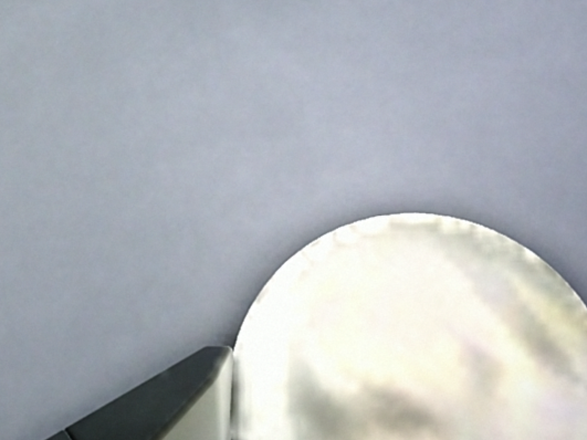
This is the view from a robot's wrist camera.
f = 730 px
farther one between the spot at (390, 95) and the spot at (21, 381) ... the spot at (390, 95)
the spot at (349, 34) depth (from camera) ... 15.5 centimetres
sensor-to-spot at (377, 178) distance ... 13.9 centimetres
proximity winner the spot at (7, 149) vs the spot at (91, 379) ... the spot at (91, 379)
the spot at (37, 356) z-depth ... 12.6 centimetres
